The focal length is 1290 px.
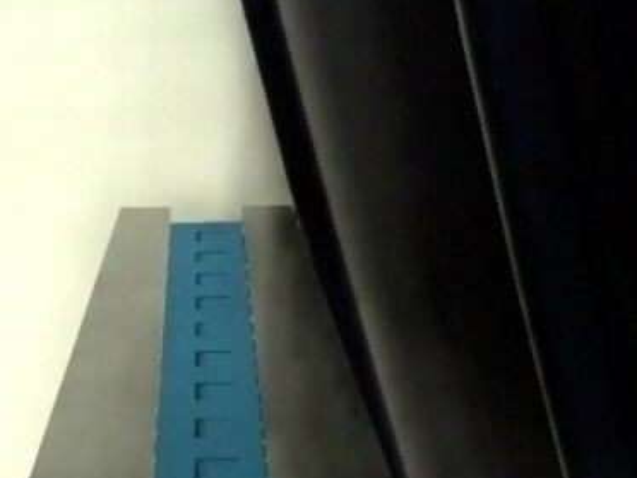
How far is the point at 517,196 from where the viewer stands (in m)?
0.073

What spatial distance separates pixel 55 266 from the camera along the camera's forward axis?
0.363ft

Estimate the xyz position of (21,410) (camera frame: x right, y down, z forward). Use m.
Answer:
(-0.026, 0.015, 0.112)

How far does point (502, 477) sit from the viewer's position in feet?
0.295

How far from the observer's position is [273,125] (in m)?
0.116

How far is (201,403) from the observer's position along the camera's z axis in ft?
0.207

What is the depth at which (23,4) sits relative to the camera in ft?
0.347

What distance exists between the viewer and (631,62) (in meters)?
0.063

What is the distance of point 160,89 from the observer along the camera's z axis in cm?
11.2

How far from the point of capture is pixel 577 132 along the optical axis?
7.0 centimetres

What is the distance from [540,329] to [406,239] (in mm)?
18

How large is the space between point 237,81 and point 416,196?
0.101 feet

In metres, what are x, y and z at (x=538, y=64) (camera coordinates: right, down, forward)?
(0.011, -0.009, 0.070)

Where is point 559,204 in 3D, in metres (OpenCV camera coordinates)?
(0.013, -0.002, 0.072)
